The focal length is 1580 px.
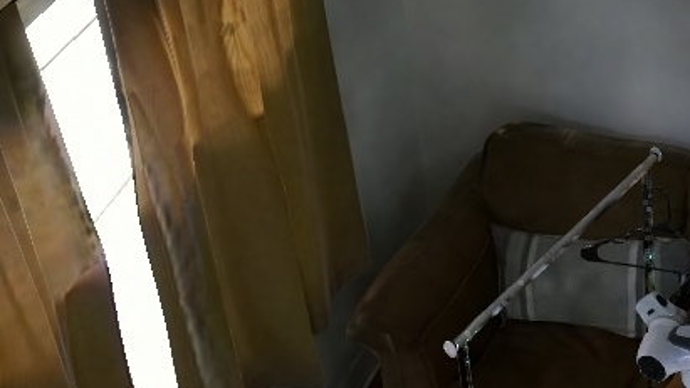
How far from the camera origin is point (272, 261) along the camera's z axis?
13.937ft

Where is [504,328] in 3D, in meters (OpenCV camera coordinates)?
(0.511, 0.430, 5.043)

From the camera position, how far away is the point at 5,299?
3279 mm

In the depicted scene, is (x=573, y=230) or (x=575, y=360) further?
(x=575, y=360)

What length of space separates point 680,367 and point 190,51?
137.3 centimetres

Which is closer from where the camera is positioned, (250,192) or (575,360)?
(250,192)

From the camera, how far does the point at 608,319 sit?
488.6cm

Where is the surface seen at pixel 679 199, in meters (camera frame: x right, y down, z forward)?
(1.045, 0.016, 4.903)

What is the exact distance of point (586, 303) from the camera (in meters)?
4.90

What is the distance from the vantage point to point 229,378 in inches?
163.76

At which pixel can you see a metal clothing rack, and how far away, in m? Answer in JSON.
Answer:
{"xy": [459, 348], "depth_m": 3.250}

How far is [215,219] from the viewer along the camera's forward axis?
4.08 m

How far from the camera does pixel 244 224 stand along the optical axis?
4.18 meters

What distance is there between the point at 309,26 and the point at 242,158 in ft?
1.53

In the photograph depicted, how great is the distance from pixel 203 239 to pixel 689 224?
174.6 cm

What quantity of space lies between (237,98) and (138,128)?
0.41m

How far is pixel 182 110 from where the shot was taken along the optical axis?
3722mm
